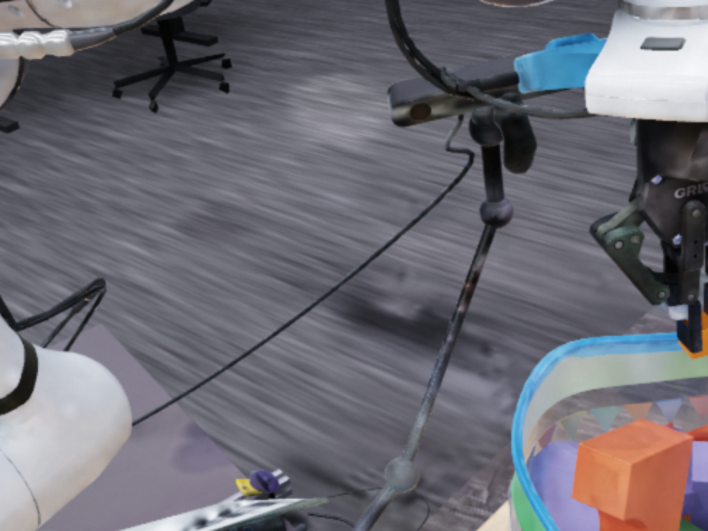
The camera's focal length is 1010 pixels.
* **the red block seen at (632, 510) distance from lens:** 0.59 m
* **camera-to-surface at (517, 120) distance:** 0.90 m
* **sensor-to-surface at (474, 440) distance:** 2.54 m
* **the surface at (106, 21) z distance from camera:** 0.56 m
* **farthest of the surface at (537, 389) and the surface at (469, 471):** The surface at (469, 471)
